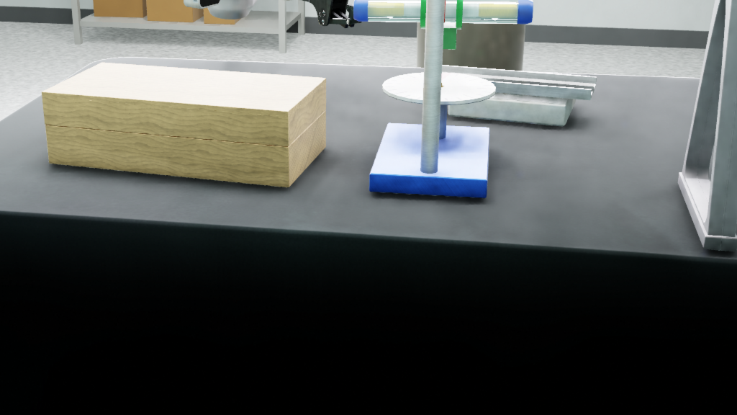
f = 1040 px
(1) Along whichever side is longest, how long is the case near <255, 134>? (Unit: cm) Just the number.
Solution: 28.3
